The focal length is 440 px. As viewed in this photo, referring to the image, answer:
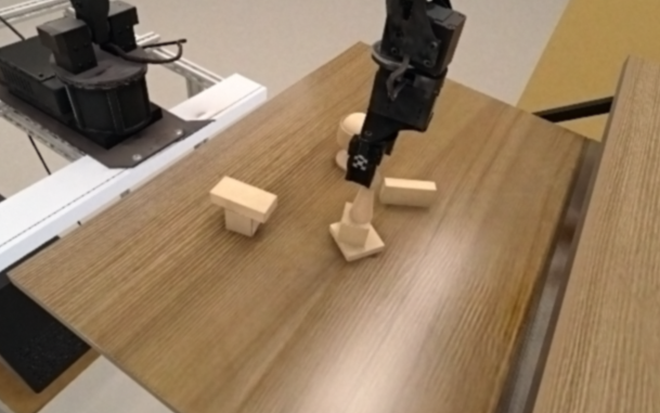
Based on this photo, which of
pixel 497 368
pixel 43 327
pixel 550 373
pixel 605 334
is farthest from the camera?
pixel 43 327

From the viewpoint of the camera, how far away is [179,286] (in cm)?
41.0

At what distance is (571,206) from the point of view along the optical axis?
0.555 meters

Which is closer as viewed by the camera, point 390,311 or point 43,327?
point 390,311

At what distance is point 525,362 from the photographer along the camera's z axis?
1.308 feet

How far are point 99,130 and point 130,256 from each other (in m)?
0.188

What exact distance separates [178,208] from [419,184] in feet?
0.878

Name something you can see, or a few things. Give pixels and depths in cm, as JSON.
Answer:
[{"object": "flat square wooden block", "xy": [350, 249], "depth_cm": 45.2}, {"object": "rectangular wooden block", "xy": [258, 209], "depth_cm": 42.7}]

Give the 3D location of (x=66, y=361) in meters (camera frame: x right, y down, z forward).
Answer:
(-0.501, 0.295, 0.853)

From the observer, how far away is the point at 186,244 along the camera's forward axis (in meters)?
0.443

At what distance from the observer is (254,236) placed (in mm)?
460

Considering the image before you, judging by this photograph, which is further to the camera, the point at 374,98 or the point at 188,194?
the point at 188,194

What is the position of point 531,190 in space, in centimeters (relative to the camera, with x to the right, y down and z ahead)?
(26.2, -2.1, 56.7)

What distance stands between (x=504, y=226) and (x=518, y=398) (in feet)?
0.672

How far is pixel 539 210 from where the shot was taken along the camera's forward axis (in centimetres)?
54.2

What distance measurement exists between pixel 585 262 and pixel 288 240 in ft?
0.891

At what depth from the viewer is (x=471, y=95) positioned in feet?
2.333

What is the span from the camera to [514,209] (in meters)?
0.538
